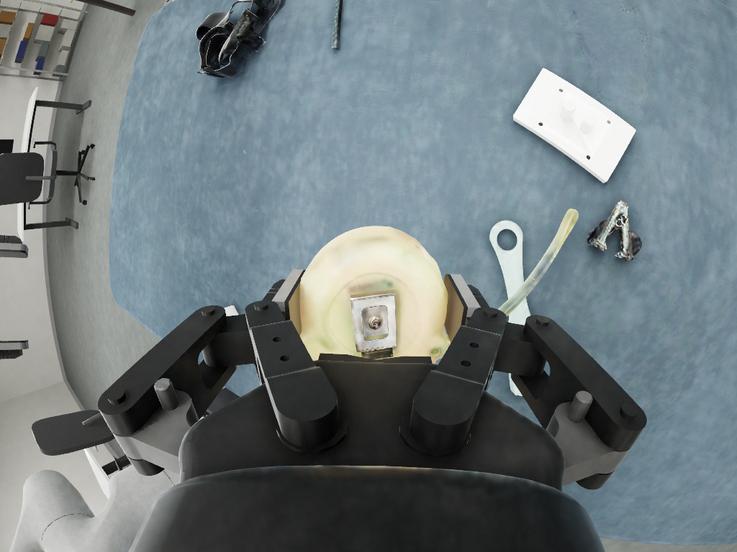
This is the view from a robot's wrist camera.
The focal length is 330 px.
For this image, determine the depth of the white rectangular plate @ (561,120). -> Its depth is about 22.4 cm.
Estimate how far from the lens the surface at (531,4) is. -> I'd estimate 21.6 cm.
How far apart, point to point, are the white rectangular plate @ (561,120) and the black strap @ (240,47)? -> About 39.5 cm.
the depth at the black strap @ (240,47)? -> 34.2 cm.
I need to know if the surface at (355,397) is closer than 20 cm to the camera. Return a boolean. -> true
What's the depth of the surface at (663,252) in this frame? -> It's 20.7 cm away.
